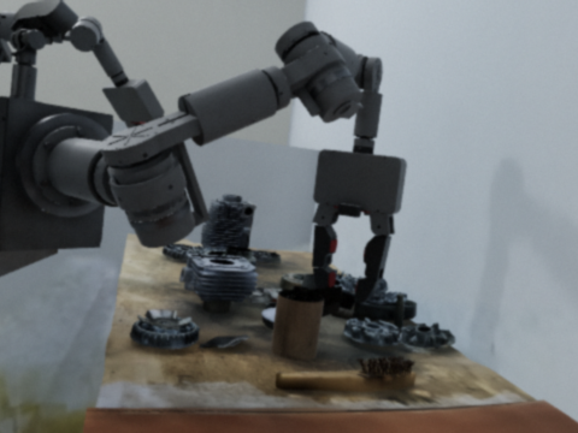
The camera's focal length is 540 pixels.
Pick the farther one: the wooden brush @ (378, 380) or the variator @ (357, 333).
the variator

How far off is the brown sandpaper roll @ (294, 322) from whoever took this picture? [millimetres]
approx. 856 mm

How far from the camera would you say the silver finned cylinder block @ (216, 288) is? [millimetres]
approx. 1027 mm

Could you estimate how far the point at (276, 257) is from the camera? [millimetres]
approx. 1602 mm

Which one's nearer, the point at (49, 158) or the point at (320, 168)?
the point at (49, 158)

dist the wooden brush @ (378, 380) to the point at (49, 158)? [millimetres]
approx. 598 mm

